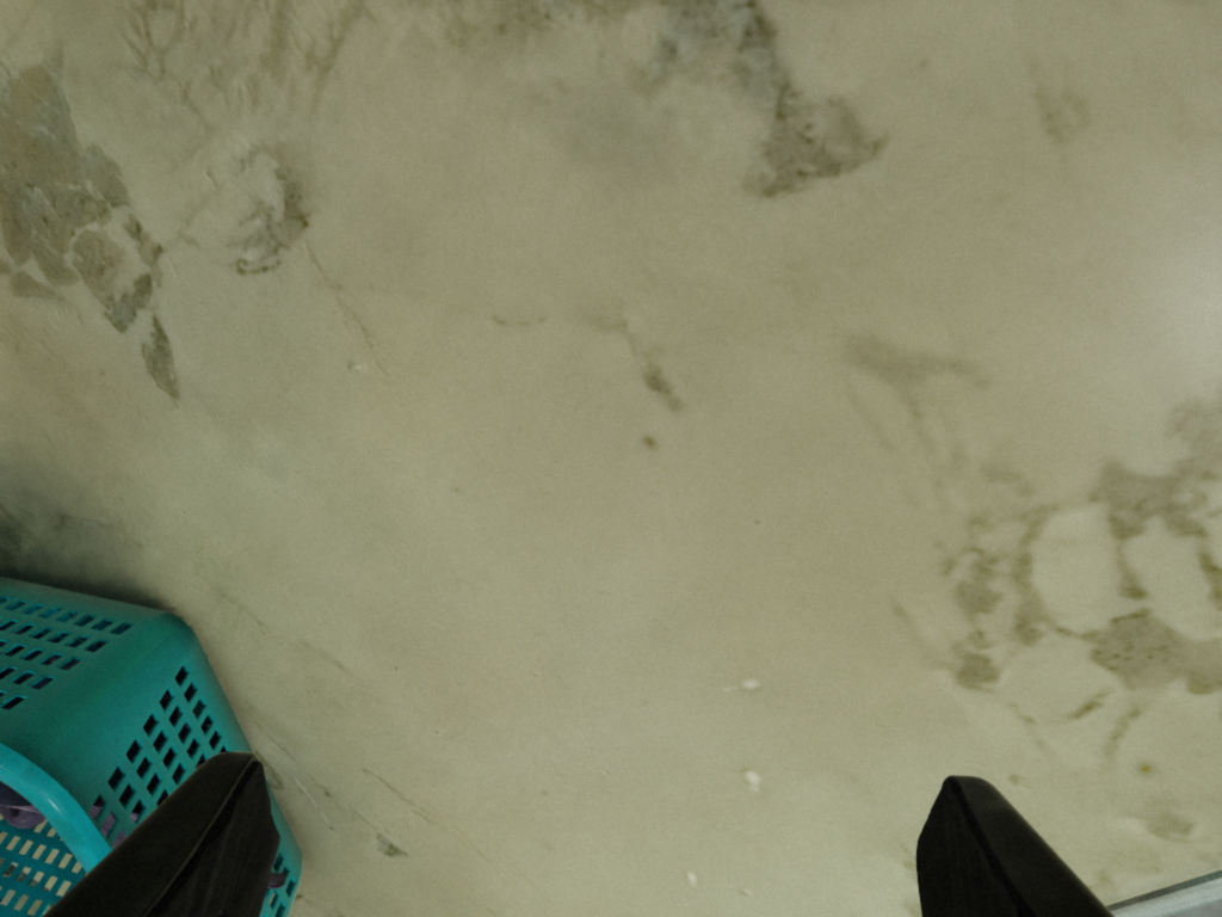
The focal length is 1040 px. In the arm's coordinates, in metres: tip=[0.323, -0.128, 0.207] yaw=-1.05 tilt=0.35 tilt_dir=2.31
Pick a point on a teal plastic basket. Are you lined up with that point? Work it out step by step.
Teal plastic basket: at (74, 740)
Going straight down, the gripper lands at: (892, 156)
Error right in the picture ≈ -0.245 m
Error up in the picture ≈ -0.244 m
Picture right, in the arm's axes = (cos(yaw), sin(yaw)) = (cos(-1.05), sin(-1.05)) = (0.498, -0.867)
Picture up, in the arm's axes = (-sin(yaw), cos(yaw)) = (0.867, 0.498)
Move = error right * picture right + error up * picture up = -0.245 * (0.498, -0.867) + (-0.244) * (0.867, 0.498) = (-0.334, 0.091) m
Target = tip + move = (0.323, -0.128) + (-0.334, 0.091) = (-0.011, -0.037) m
Distance to move = sqrt((-0.334)^2 + 0.091^2) = 0.346 m
Lined up (within 0.02 m)? 0.346 >= 0.02, so no
